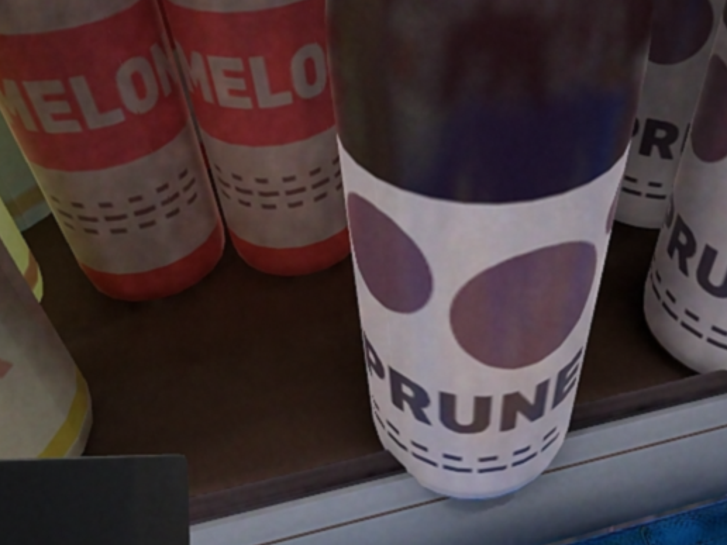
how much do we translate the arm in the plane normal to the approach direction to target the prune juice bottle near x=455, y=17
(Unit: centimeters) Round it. left: 1; up: 7
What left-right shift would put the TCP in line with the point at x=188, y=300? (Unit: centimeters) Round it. left: 11
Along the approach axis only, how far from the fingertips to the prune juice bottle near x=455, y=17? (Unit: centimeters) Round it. 2
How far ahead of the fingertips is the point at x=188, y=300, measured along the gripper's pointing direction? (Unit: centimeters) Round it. 18
